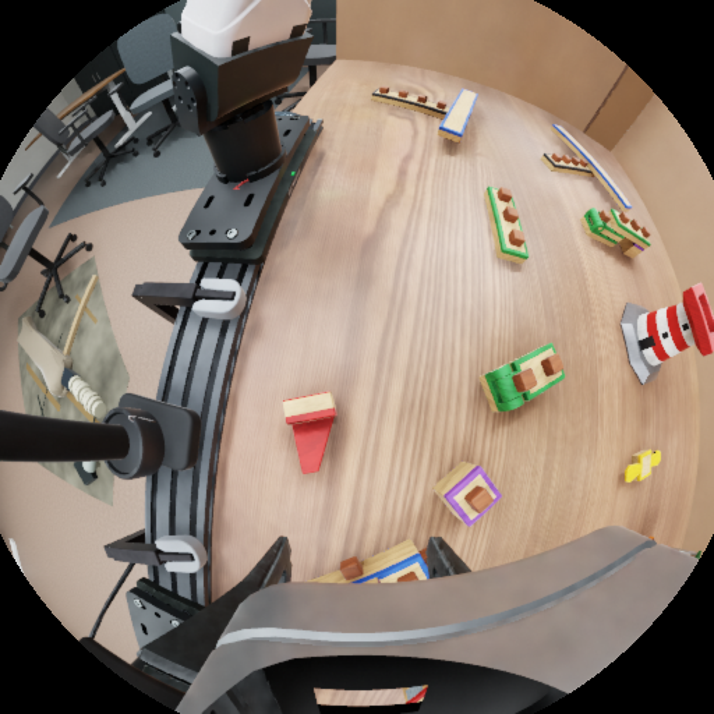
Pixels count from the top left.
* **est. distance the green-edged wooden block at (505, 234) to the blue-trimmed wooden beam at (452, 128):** 172mm
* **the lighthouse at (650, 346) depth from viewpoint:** 192mm
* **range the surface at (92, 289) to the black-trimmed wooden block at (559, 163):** 1949mm
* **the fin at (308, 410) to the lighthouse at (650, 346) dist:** 385mm
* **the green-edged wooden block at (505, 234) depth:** 225mm
